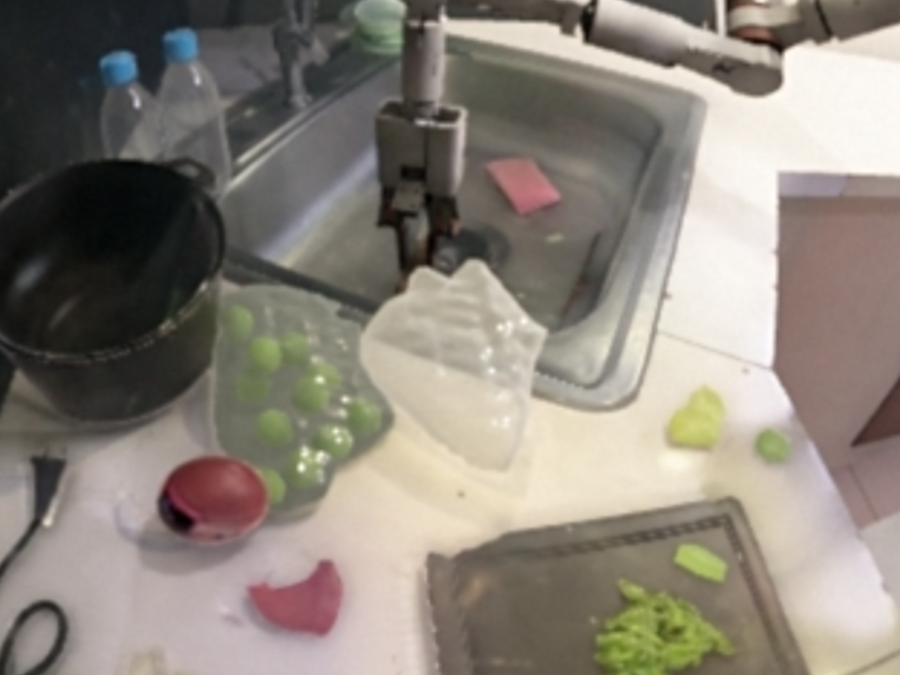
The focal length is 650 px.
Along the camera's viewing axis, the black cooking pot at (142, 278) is 51.7 centimeters out.
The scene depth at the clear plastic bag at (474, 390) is 40.3 centimeters.
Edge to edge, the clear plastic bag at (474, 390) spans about 12.2 centimeters.
